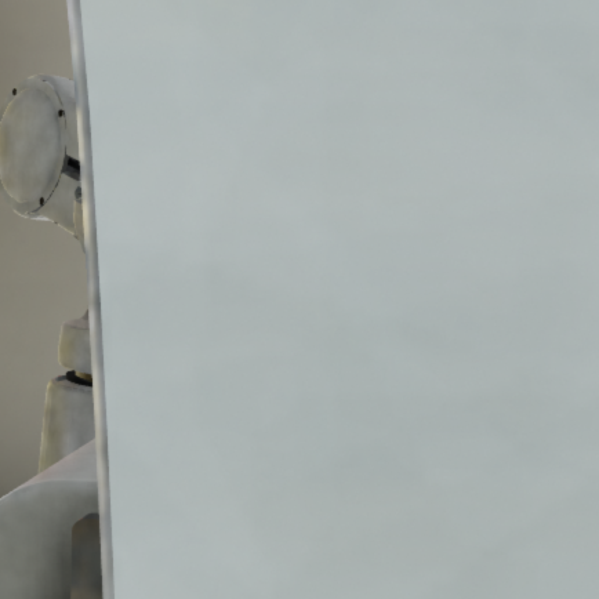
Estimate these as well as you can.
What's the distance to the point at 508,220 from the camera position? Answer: 9.0 cm
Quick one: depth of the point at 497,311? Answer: 9.2 cm
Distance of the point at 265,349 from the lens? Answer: 9.5 cm
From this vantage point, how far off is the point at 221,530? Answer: 9.9 cm
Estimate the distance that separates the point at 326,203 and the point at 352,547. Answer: 2.6 cm
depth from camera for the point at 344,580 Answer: 9.9 cm
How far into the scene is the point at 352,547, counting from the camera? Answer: 9.9 cm
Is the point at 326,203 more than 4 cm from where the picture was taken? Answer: yes
